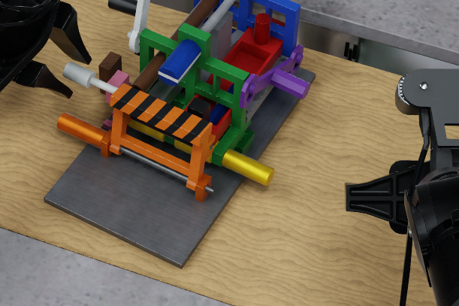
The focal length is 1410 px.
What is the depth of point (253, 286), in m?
1.227
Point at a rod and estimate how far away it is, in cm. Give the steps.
Position in the image: (78, 131)
Edges: (58, 118), (101, 139)
Size in pixels = sqrt((101 - 58)**2 + (139 - 118)**2) = 48 px
True size ~ 4.7 cm
Depth = focal length * true size / size in pixels = 1410 * 4.7 / 48 = 138.1 cm
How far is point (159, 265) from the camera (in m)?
1.238
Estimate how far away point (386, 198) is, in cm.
105.2
